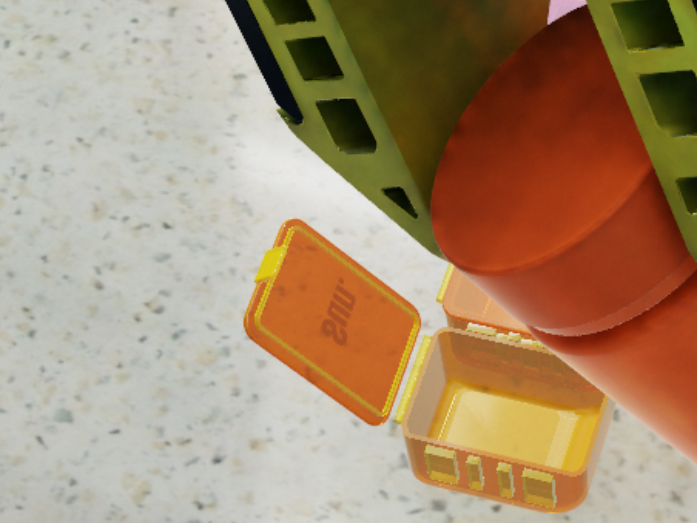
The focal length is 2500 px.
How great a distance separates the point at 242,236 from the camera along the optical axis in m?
0.55

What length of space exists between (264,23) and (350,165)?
0.03 meters

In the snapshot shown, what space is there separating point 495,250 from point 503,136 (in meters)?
0.02

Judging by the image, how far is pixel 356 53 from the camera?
383mm

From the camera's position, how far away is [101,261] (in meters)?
0.55

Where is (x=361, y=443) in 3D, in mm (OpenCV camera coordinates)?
(3, 38, 516)

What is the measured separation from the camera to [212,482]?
516 mm

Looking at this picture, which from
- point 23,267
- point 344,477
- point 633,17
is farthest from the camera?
point 23,267

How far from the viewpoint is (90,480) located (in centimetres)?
51.9

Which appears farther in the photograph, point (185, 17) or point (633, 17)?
point (185, 17)

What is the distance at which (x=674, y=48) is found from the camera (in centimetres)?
33.1

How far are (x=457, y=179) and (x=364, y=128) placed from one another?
0.03 meters

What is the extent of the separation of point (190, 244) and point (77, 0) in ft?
0.25

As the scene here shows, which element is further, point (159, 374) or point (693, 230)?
point (159, 374)

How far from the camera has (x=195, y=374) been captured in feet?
1.74

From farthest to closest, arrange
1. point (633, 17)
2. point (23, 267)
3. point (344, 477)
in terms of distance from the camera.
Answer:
point (23, 267) > point (344, 477) > point (633, 17)

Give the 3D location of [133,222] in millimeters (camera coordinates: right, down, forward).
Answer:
(-48, -9, 553)

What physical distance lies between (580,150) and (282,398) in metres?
0.17

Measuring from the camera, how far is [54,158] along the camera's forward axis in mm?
566

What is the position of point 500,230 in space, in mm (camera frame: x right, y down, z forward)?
(22, -5, 367)

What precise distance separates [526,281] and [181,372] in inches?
7.17

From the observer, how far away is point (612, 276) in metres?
0.36
